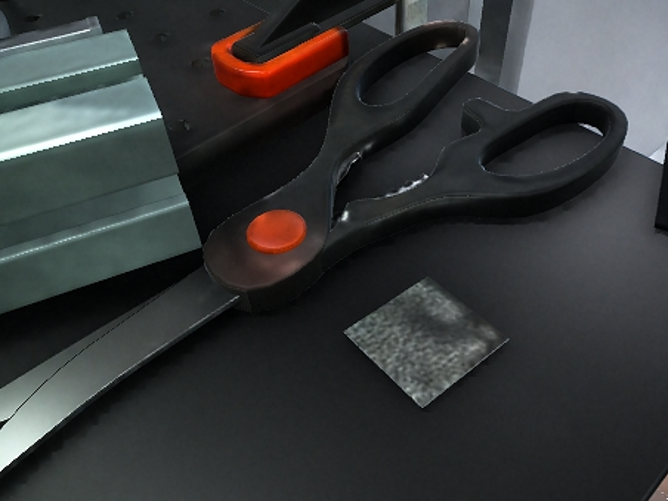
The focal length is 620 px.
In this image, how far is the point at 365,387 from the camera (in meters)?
0.139

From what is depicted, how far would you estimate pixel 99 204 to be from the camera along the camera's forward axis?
0.481 feet

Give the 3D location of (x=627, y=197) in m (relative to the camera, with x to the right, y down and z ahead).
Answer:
(0.084, -0.015, 0.175)

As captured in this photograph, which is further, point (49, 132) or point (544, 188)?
point (544, 188)

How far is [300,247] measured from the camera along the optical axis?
0.507 feet

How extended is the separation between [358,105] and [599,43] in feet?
0.762

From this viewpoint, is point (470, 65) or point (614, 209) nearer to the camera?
point (614, 209)

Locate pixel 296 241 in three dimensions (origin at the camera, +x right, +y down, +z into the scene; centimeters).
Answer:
(-0.9, -0.2, 15.4)

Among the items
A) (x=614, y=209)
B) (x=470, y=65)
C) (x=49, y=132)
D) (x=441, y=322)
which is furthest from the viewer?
(x=470, y=65)

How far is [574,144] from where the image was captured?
19.2 cm

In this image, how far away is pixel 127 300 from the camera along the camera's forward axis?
0.525ft

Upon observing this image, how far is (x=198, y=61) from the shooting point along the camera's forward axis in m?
0.215

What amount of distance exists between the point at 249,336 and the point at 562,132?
119 mm

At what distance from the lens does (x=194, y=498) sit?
0.125 m

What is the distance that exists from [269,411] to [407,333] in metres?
0.036

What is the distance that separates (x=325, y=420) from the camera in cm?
13.4

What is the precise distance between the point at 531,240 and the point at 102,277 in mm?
109
